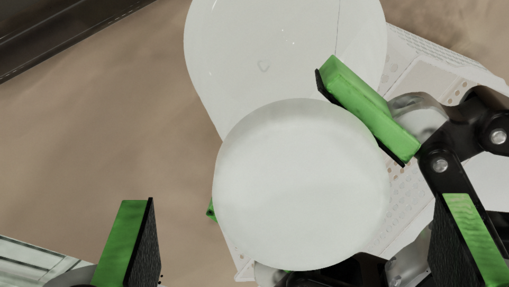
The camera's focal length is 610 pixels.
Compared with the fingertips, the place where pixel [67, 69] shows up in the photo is higher.
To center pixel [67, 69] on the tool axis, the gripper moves 150 mm to the left and 46 mm down.
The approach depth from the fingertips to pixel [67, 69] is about 262 mm.
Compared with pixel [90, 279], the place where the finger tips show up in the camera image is higher.
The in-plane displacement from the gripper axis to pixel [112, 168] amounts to 142 mm to the left and 153 mm down.
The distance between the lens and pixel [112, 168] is 523 mm.
